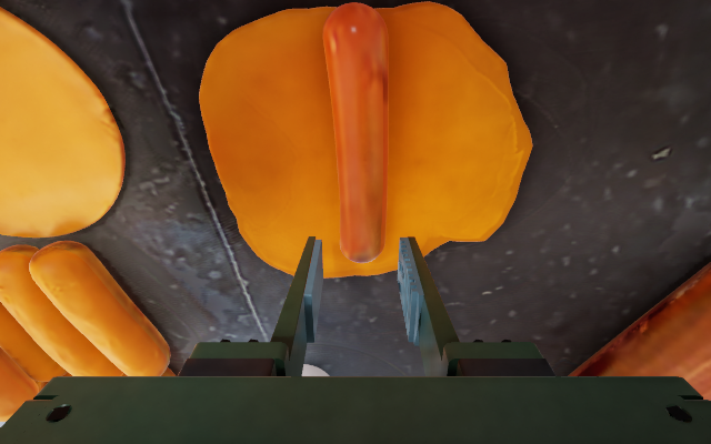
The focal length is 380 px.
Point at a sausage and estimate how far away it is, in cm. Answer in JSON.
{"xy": [358, 72], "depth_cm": 13.9}
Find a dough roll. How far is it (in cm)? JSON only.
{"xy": [109, 319], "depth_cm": 24.1}
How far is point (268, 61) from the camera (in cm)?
16.2
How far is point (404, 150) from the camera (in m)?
0.182
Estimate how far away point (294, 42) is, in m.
0.157
